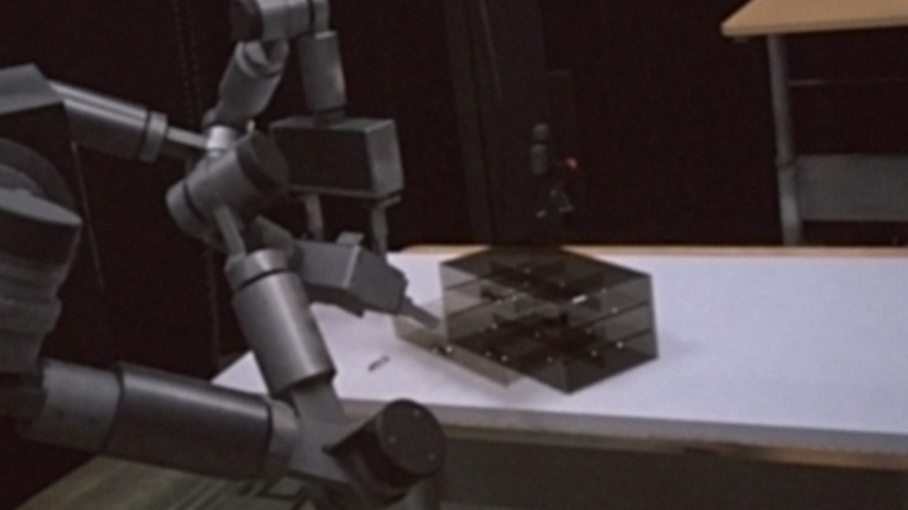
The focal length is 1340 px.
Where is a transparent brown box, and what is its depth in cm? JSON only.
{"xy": [601, 341], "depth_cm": 145.4}
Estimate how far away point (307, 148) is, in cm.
152.2
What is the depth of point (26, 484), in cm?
244.6
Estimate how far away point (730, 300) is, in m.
1.65
